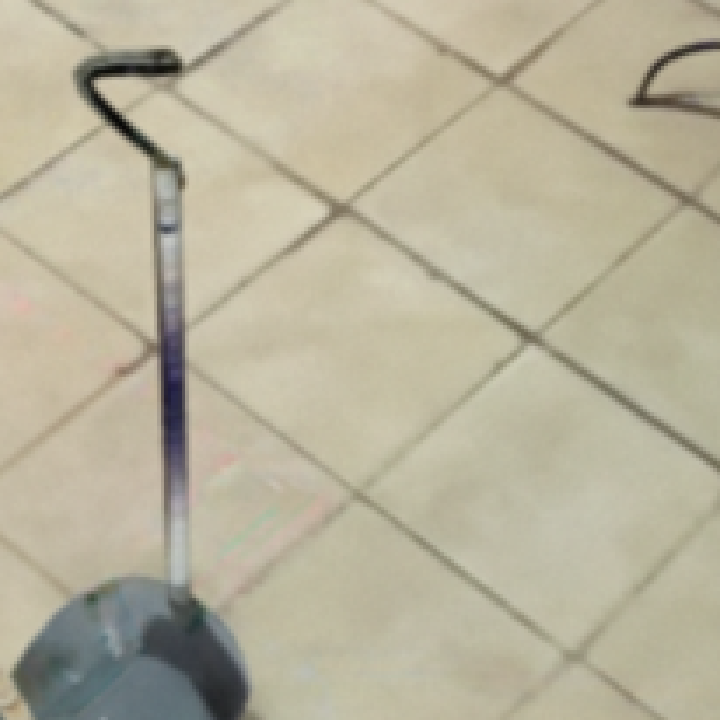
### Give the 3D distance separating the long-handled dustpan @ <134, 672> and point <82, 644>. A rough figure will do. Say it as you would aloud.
six centimetres

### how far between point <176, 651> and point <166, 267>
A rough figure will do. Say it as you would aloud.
fifty-six centimetres

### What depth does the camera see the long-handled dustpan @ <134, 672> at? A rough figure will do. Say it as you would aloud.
two hundred one centimetres

